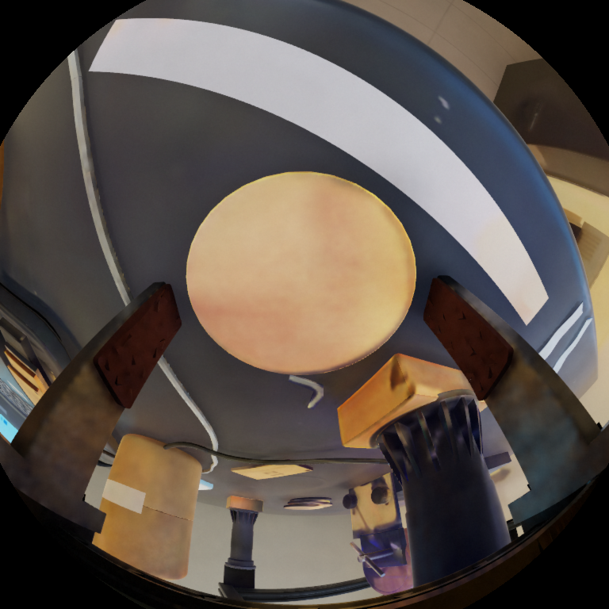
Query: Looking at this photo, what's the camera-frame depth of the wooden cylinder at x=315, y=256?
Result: 63 mm
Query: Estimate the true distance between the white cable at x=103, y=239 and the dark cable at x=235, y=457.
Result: 160 mm
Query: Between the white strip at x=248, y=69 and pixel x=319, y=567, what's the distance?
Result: 917 mm
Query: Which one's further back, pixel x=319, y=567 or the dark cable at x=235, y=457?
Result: Pixel x=319, y=567
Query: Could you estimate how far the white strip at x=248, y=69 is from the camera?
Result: 35 mm
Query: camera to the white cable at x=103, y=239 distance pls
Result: 55 mm
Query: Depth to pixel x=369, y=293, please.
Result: 70 mm
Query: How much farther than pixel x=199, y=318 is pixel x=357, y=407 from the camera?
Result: 21 mm
